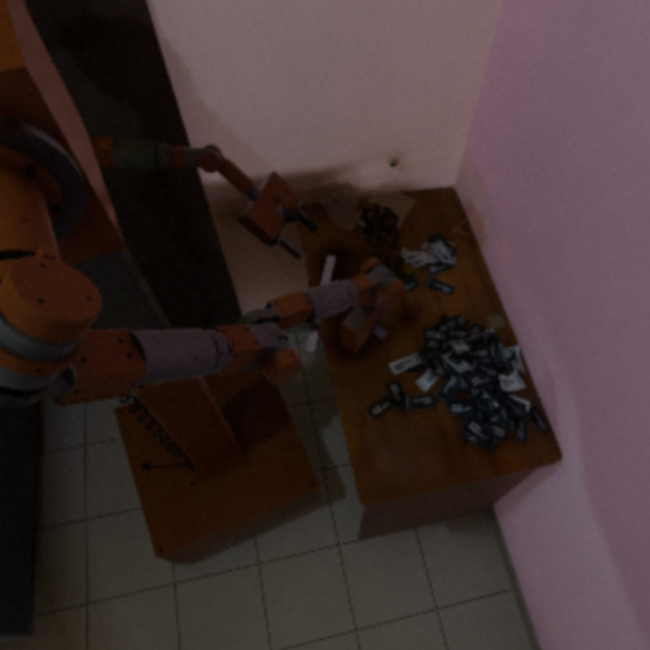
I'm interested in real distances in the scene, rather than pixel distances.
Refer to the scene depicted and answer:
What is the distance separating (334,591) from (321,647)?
186mm

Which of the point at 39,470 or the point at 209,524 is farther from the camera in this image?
the point at 39,470

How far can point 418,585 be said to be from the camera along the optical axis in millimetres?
1728

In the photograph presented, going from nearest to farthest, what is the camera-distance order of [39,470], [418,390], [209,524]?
[418,390]
[209,524]
[39,470]

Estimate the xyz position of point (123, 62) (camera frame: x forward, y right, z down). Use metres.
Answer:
(1.275, -0.429, -0.558)

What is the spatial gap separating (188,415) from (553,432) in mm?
969

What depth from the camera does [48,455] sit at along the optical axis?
2059 mm

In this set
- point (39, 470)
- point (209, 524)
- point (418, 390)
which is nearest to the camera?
point (418, 390)

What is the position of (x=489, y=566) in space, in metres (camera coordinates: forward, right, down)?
(1.752, 0.629, 0.920)

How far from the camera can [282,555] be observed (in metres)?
1.811

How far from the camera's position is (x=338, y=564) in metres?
1.783

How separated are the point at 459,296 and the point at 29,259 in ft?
4.059

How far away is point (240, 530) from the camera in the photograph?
1.714m

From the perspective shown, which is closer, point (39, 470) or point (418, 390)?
point (418, 390)

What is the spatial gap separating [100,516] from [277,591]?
725 millimetres

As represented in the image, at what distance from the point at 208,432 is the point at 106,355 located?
37.47 inches

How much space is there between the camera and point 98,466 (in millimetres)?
2026

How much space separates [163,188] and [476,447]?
1.132 metres

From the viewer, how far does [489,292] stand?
1.526 meters

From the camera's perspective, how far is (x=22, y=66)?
56.0 cm

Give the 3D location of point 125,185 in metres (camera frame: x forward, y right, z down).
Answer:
(1.531, -0.529, -0.359)

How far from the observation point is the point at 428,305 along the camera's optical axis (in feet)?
4.939
